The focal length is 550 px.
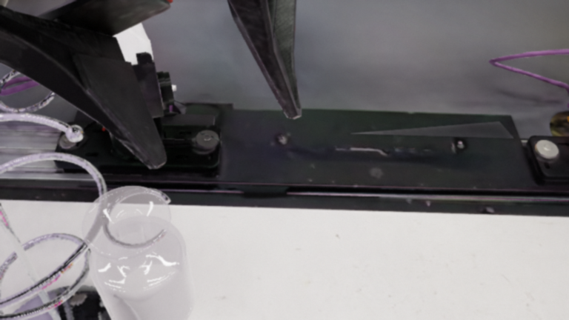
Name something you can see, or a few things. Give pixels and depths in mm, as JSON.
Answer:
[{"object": "clear glass", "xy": [161, 267], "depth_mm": 381}]

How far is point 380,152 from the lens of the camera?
736 millimetres

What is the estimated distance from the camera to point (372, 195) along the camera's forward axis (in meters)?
0.71

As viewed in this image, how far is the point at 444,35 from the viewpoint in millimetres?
904

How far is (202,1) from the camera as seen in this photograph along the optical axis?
92.4 centimetres

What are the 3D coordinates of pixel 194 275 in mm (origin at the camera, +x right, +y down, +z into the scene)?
(-98, 126, 606)

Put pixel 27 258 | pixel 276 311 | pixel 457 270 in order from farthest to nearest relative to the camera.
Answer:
pixel 457 270 > pixel 276 311 > pixel 27 258

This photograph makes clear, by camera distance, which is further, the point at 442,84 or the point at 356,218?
the point at 442,84

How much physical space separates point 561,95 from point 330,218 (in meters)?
0.43

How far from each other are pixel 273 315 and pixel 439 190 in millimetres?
273

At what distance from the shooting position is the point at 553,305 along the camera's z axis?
61.0 centimetres

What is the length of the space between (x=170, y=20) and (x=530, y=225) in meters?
0.61

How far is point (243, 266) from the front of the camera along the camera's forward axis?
616mm

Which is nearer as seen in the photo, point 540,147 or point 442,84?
point 540,147

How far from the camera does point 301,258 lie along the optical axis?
62.7cm

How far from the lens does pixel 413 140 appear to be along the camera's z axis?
2.469ft

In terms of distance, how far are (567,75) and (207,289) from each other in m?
0.64

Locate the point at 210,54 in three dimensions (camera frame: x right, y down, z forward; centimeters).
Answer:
(-11.2, -16.0, 84.0)
